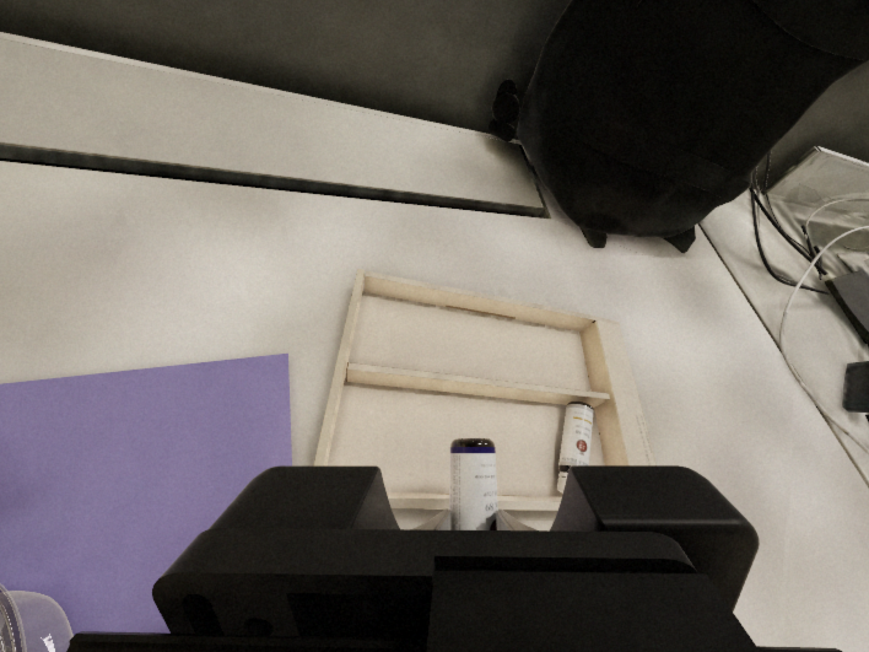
How far away does the white bottle located at (573, 448) sit from the point where this was shot? Report lengths in mm.
Answer: The white bottle located at (573, 448) sits about 251 mm away.
Is the white bottle located at (573, 448) rightward of where the gripper currently is? Yes or no?
Answer: yes
